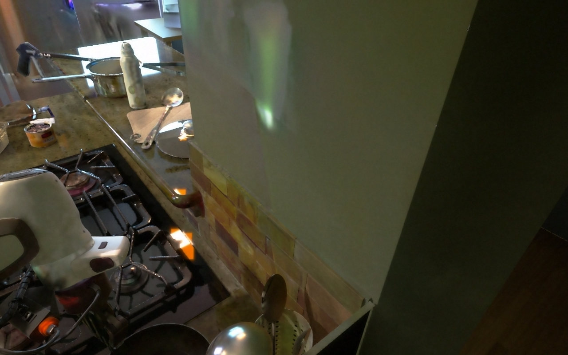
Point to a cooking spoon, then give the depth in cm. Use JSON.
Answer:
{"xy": [269, 297], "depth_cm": 57.0}

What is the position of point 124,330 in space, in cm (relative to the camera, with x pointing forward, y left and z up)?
(58.7, 26.1, -25.0)

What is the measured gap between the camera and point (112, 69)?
129.6cm

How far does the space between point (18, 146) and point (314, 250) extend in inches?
48.71

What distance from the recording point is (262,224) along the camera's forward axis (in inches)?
25.29

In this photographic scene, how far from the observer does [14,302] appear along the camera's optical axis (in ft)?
1.665

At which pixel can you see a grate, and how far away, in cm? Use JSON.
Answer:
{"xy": [142, 212], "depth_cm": 97.8}

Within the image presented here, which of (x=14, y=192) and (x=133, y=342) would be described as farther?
(x=133, y=342)

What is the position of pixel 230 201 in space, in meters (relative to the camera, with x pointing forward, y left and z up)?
(0.717, 0.106, -0.048)

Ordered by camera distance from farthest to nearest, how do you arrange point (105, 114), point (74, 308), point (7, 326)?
point (105, 114) > point (7, 326) > point (74, 308)

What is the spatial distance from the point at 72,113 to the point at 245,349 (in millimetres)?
1424

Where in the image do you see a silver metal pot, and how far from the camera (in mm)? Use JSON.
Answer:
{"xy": [111, 84], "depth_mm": 1179}

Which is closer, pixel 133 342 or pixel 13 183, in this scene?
pixel 13 183

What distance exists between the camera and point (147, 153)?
3.140ft

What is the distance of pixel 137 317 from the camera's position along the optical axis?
76.2 centimetres

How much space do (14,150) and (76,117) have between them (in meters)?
0.271

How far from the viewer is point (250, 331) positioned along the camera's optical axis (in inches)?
17.33

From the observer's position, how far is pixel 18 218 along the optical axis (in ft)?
1.586

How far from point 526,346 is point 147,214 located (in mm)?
1840

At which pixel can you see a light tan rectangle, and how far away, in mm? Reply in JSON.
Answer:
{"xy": [140, 119], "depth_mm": 1090}

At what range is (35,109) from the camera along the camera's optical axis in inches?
58.90
